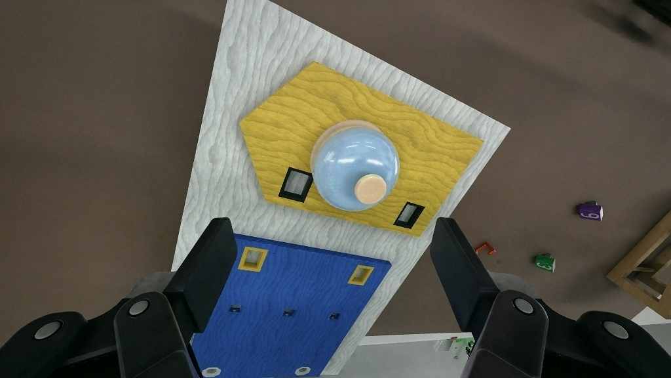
- Along the hand's own axes, what displacement gets it to the arrow sign at (x=289, y=123) (mm)?
= left: 30 / up: 26 / forward: 69
- With depth held fixed, what translation aligns the gripper with pixel (x=487, y=83) (mm)?
= right: 171 / up: 31
- I need the distance from the fingertips to the light blue dome at (x=355, y=178). [mm]
= 44
- Where is pixel (x=170, y=218) left-right relative to the gripper fingers, and how far (mm)?
= left: 182
- gripper to pixel (x=304, y=339): go left or go right?
= left
- What up/down adjustment of the end effector, in its own frame, centers it on pixel (x=170, y=218) (mm)?
= down: 97
- What's the range from the camera to pixel (x=487, y=83) (mm)?
= 287
- What is the depth gap between the gripper fingertips and pixel (x=304, y=339), along the approach direction only (mm)?
= 67
